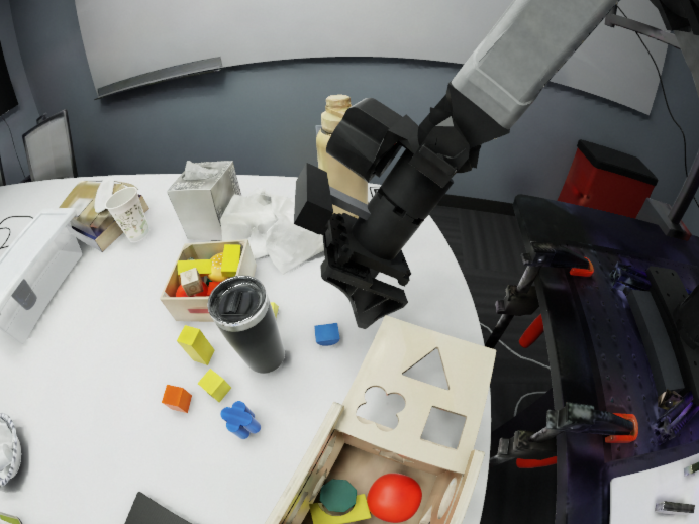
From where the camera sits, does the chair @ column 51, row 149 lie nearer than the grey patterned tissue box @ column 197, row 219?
No.
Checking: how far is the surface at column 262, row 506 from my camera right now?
28.5 cm.
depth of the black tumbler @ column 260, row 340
34.6 cm.
